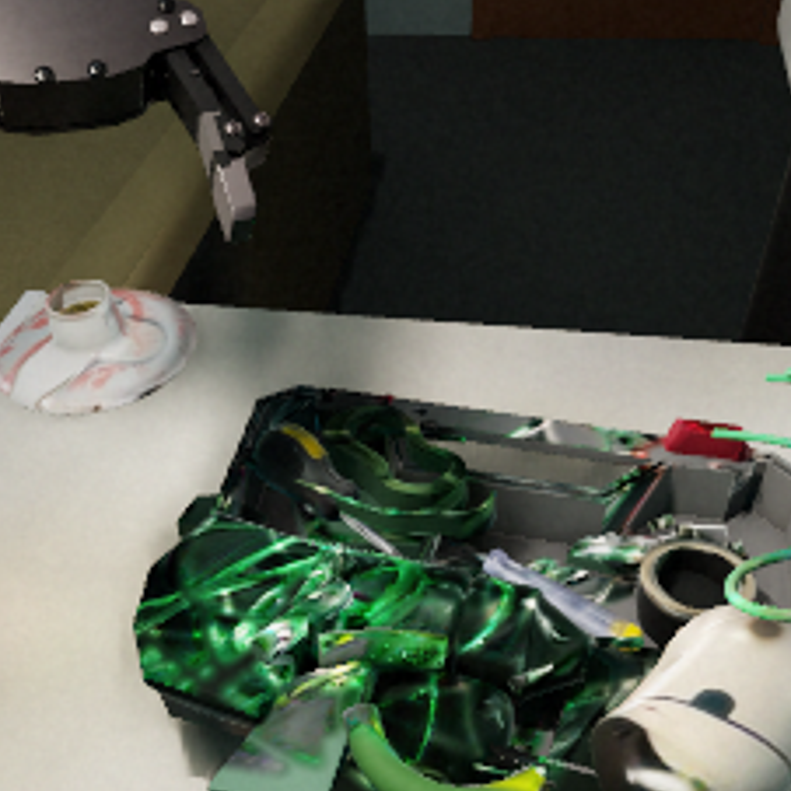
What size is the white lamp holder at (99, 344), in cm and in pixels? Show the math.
Real size ≈ 13.3 cm
Opposite edges: (0, 348), (195, 348)
Apparent size = 195 - 0 = 195 px
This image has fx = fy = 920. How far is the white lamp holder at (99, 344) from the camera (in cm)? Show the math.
Distance from the camera = focal length * real size / apparent size = 920 * 13.3 / 195 = 62.7 cm
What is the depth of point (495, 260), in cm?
204.3
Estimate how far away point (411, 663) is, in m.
0.366
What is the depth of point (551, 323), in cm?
185.9
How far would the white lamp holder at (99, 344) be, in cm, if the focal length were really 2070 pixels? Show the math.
Distance from the camera = focal length * real size / apparent size = 2070 * 13.3 / 195 = 141.2 cm
